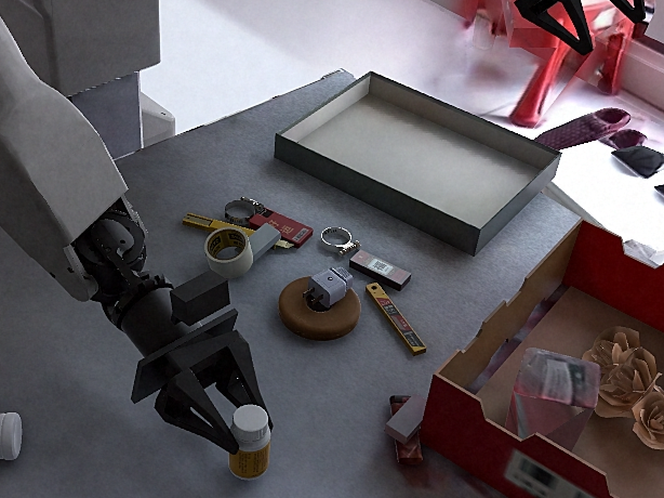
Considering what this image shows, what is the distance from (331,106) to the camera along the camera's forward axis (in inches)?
49.30

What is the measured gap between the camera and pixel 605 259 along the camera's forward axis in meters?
1.000

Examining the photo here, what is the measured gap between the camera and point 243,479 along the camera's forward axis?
797 millimetres

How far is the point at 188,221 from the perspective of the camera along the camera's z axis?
41.92 inches

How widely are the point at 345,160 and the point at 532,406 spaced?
478mm

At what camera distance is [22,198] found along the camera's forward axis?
0.775 metres

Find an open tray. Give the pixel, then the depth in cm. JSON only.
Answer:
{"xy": [376, 162], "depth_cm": 119.7}

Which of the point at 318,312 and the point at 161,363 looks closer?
the point at 161,363

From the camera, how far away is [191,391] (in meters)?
0.763

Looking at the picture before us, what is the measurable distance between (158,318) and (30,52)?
20.39 inches

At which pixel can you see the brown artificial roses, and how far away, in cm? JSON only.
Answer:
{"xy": [639, 375], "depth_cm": 89.3}

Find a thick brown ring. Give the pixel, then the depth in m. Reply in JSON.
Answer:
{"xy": [291, 311], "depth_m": 0.954}

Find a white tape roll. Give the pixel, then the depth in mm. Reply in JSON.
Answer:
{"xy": [236, 235], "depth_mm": 1012}

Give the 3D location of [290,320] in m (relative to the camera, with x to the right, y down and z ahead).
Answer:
(-0.042, 0.073, 0.946)

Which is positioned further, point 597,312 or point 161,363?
point 597,312

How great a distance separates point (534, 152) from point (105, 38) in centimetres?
56.4

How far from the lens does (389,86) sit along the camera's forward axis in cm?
129.5

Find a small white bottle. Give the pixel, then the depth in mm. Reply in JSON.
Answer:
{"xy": [251, 453], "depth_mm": 773}

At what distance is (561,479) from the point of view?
0.771m

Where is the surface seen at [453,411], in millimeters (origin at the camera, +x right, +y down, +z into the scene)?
(106, 141, 813)

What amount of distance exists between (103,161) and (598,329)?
1.770 ft

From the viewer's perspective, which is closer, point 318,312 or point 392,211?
point 318,312

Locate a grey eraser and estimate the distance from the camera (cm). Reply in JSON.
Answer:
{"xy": [403, 427], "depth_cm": 84.5}
